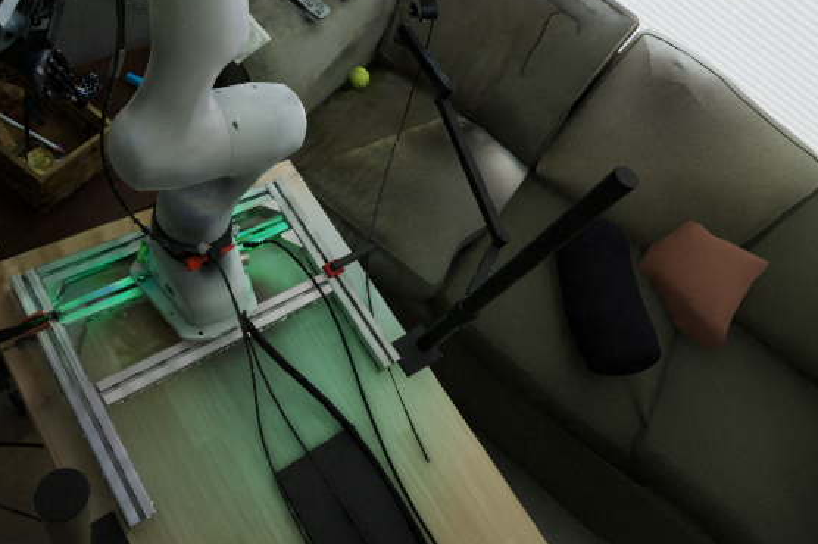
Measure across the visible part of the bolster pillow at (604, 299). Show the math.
True span ≈ 18.6 cm
Endpoints: (565, 312), (638, 289)
Span in the image = √((638 - 565)² + (312 - 289)²) = 77 px
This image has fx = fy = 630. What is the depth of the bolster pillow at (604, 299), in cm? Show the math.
Depth = focal length × true span / span in the image = 630 × 18.6 / 77 = 152.2 cm
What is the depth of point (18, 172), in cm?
116.6
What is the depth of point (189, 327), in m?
1.00
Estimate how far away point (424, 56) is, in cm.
127.7
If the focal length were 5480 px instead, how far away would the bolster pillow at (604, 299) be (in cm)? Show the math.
Depth = focal length × true span / span in the image = 5480 × 18.6 / 77 = 1323.7 cm
